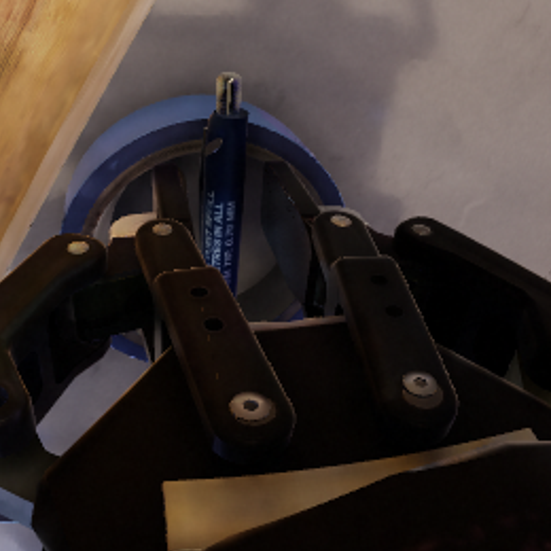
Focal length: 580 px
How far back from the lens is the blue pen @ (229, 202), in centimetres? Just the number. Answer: 16.0
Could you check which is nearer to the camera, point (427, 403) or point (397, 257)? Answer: point (427, 403)
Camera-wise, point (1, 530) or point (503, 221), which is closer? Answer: point (503, 221)
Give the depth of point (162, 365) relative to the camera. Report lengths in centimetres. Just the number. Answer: 9.0
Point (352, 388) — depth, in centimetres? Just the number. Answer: 9.0
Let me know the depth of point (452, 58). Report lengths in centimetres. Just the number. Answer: 19.4
